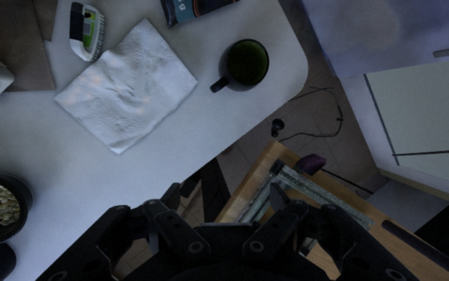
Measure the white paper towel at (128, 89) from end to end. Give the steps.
True size ≈ 27.8 cm
Opposite edges: (86, 128), (172, 50)
Size in the image = √((172 − 86)² + (128 − 50)²) = 116 px
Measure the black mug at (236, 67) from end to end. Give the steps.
True size ≈ 10.2 cm
Opposite edges: (218, 61), (264, 76)
Size in the image = √((264 − 218)² + (76 − 61)²) = 48 px
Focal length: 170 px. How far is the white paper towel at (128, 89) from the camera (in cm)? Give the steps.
Distance = focal length × true size ÷ size in the image = 170 × 27.8 ÷ 116 = 40.7 cm
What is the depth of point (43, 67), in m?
0.371
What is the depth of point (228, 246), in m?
0.080
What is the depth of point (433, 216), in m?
1.246
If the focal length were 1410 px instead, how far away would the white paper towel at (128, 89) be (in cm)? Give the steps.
Distance = focal length × true size ÷ size in the image = 1410 × 27.8 ÷ 116 = 337.9 cm
